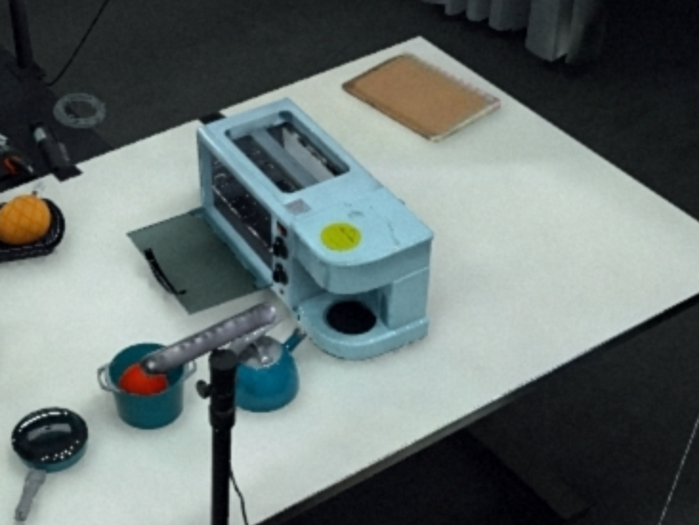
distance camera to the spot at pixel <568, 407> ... 10 ft
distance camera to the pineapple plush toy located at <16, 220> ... 7 ft
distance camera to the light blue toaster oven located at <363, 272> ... 6 ft
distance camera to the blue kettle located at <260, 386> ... 6 ft
